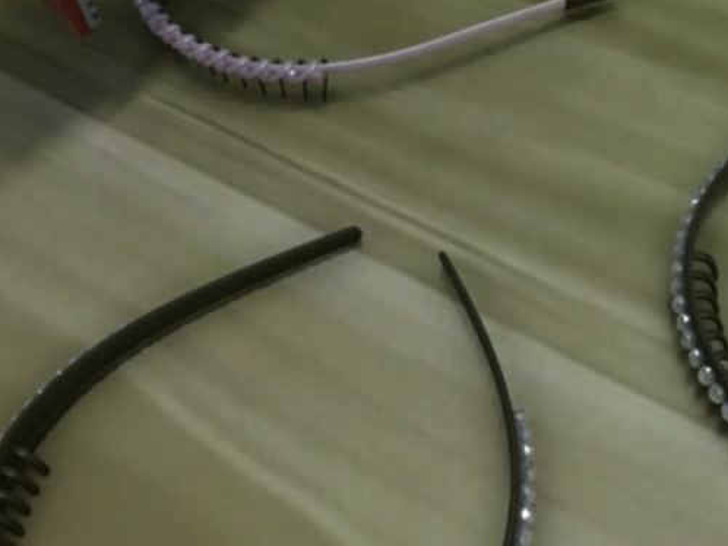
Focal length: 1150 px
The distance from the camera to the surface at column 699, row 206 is 27.7cm.
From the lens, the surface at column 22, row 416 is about 27.3cm away.
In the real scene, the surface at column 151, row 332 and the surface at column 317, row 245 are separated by 4.7cm, point to point.
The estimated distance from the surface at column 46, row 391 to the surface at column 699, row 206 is 16.4cm.
